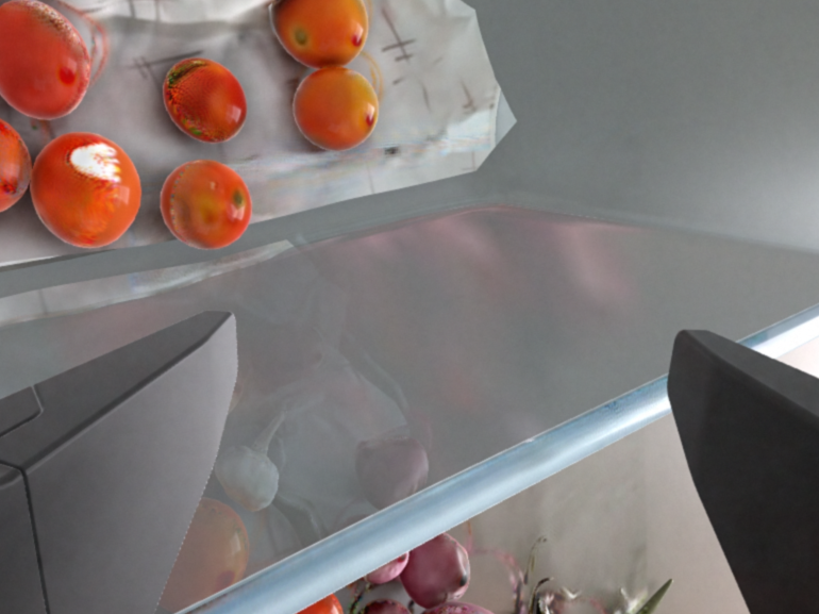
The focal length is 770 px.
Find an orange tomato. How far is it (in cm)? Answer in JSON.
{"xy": [214, 215], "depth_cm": 38.2}
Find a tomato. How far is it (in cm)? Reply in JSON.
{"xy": [90, 209], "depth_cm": 34.6}
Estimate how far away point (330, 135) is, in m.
0.439
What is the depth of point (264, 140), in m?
0.447
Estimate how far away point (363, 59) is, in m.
0.491
